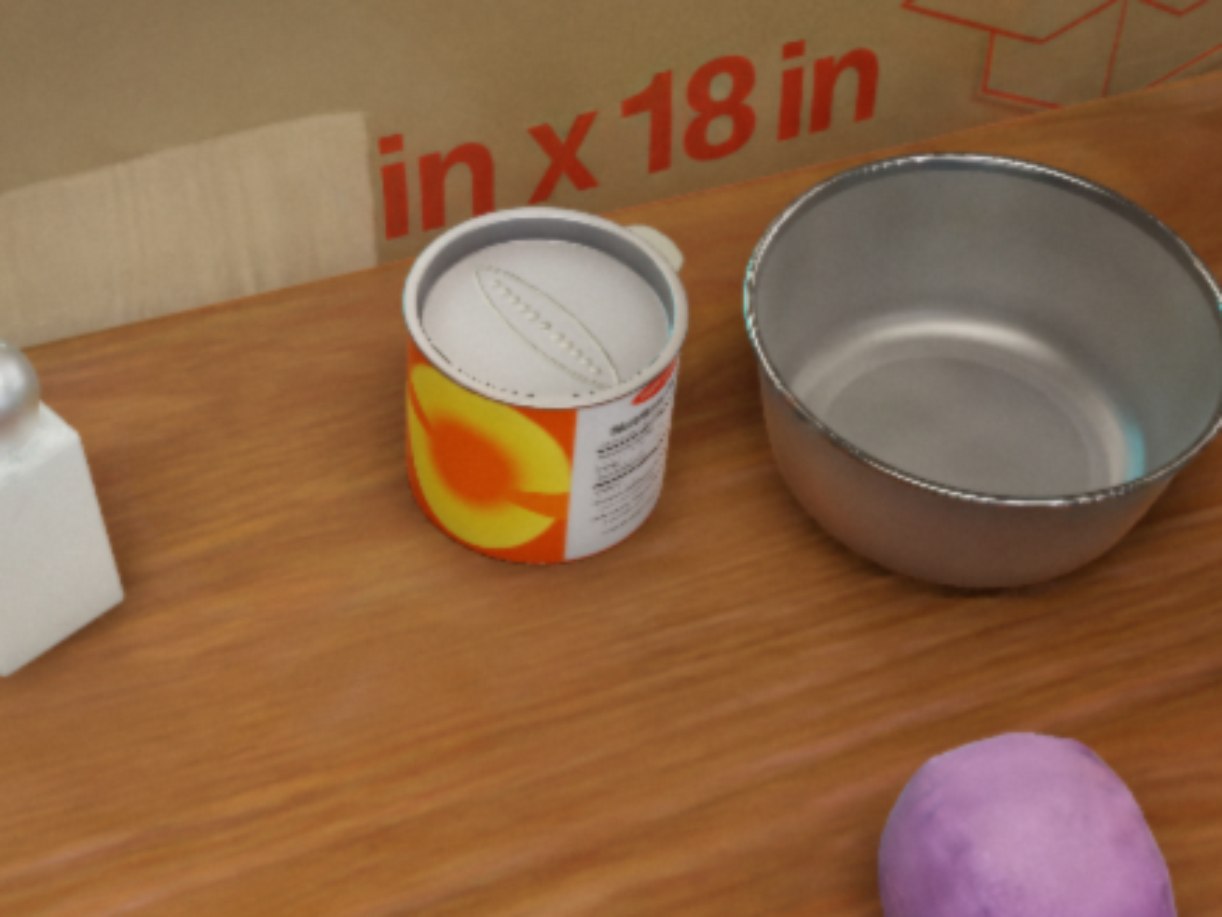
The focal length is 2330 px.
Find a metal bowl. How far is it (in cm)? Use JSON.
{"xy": [943, 336], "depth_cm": 61.6}
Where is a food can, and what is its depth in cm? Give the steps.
Position in the image: (588, 471)
Edges: (405, 445), (665, 464)
Apparent span = √((665 - 405)² + (464 - 445)²) = 261 px
True span ≈ 6.2 cm
Distance = focal length × true span / apparent span = 2330 × 6.2 / 261 = 55.3 cm
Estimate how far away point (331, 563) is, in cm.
55.7
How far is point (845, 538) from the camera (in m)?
0.560
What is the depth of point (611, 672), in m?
0.543
